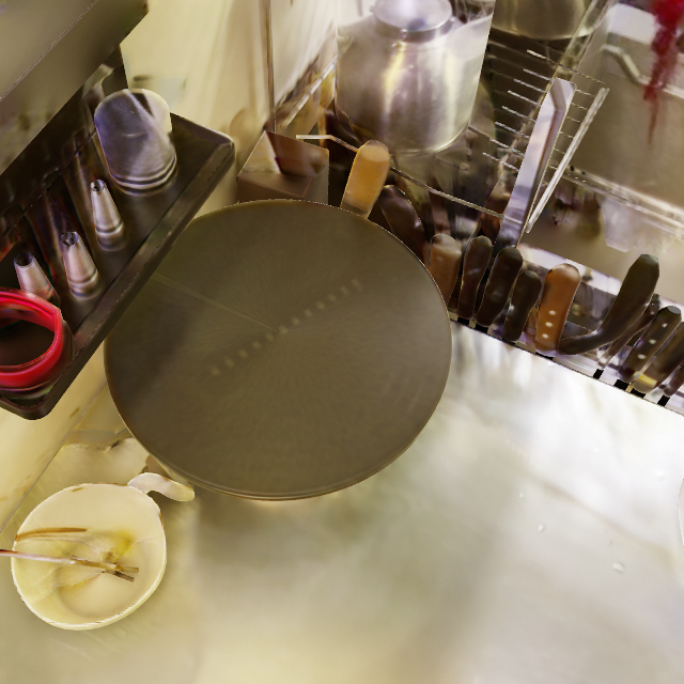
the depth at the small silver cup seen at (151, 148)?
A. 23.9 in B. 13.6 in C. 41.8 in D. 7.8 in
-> A
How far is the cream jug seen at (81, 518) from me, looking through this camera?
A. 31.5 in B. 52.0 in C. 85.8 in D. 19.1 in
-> A
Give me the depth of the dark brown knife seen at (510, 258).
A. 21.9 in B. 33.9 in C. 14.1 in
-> B
